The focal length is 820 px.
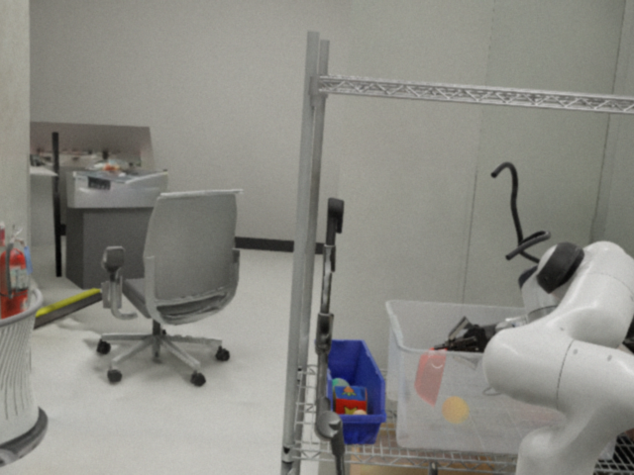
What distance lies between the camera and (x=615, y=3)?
2.725 m

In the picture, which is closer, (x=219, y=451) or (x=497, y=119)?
(x=497, y=119)

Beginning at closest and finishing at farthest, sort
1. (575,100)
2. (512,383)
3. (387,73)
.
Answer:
(512,383) → (575,100) → (387,73)

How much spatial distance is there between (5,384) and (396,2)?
5.603 ft

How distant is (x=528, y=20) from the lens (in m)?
2.746

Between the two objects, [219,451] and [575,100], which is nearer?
[575,100]

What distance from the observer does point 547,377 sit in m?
1.174

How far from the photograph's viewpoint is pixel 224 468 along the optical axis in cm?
320.1

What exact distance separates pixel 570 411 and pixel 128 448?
2.492 meters

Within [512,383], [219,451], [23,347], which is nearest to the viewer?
[512,383]

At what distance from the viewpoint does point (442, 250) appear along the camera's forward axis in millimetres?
2916

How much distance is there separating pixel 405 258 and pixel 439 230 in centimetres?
15.7

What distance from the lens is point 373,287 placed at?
2.952 metres

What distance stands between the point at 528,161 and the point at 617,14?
1.858ft

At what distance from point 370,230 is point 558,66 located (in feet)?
2.782

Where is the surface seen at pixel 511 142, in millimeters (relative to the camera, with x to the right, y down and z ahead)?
(674, -327, 2830)

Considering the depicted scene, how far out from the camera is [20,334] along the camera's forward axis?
2292mm

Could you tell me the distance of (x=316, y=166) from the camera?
220.5 cm

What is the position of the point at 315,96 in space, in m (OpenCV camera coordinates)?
(-0.003, -0.289, 1.683)

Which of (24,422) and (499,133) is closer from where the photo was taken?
(24,422)

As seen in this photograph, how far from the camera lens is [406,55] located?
2783mm

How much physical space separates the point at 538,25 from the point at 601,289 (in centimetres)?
169.2

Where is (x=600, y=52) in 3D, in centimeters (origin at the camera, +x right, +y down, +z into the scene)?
(95.9, -62.5, 275.9)
